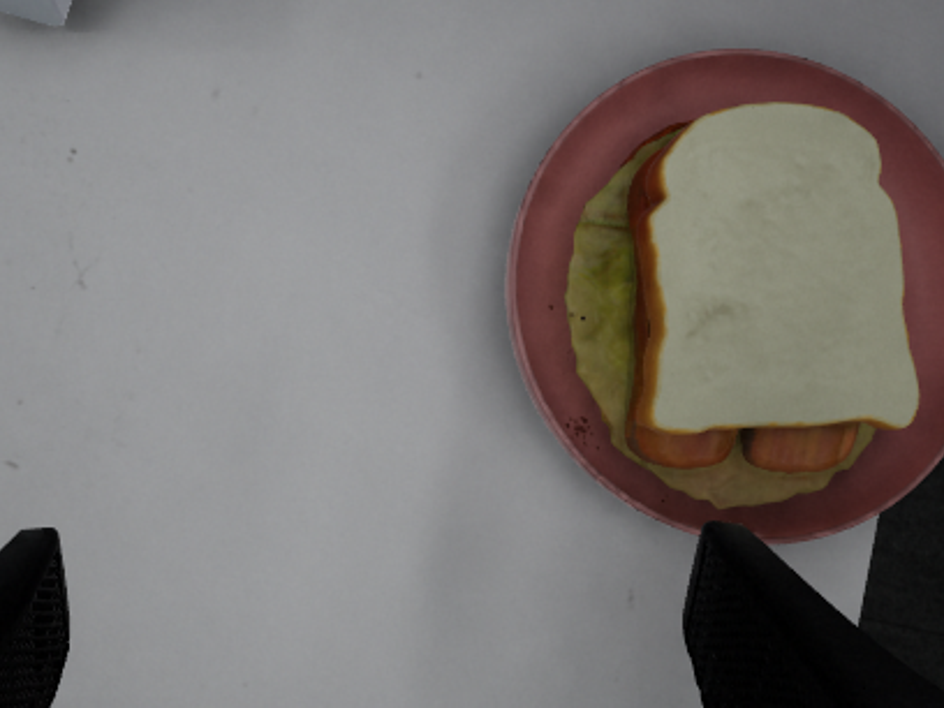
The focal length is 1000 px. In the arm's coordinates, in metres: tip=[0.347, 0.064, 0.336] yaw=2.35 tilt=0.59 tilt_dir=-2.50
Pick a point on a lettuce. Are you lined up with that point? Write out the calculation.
Lettuce: at (607, 329)
Going straight down, the gripper lands at: (314, 491)
Gap right in the image ≈ 0.120 m
Gap up in the image ≈ 0.068 m
Image right, in the arm's axes = (cos(yaw), sin(yaw)) = (cos(2.35), sin(2.35)) = (-0.703, 0.711)
Image up, in the arm's axes = (-sin(yaw), cos(yaw)) = (-0.711, -0.703)
Move = gap right × image right + gap up × image up = 0.120 × (-0.703, 0.711) + 0.068 × (-0.711, -0.703) = (-0.133, 0.038) m
Goal = tip + move = (0.347, 0.064) + (-0.133, 0.038) = (0.214, 0.102) m
Distance to move = √((-0.133)² + 0.038²) = 0.138 m
Lined up (within 0.02 m)? 0.138 ≥ 0.02, so no
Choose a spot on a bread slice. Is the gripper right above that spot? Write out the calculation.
Bread slice: at (762, 214)
Going straight down, the gripper lands at: (314, 491)
Gap right in the image ≈ 0.175 m
Gap up in the image ≈ 0.112 m
Image right, in the arm's axes = (cos(yaw), sin(yaw)) = (cos(2.35), sin(2.35)) = (-0.703, 0.711)
Image up, in the arm's axes = (-sin(yaw), cos(yaw)) = (-0.711, -0.703)
Move = gap right × image right + gap up × image up = 0.175 × (-0.703, 0.711) + 0.112 × (-0.711, -0.703) = (-0.203, 0.046) m
Goal = tip + move = (0.347, 0.064) + (-0.203, 0.046) = (0.144, 0.110) m
Distance to move = √((-0.203)² + 0.046²) = 0.208 m
Lined up (within 0.02 m)? 0.208 ≥ 0.02, so no
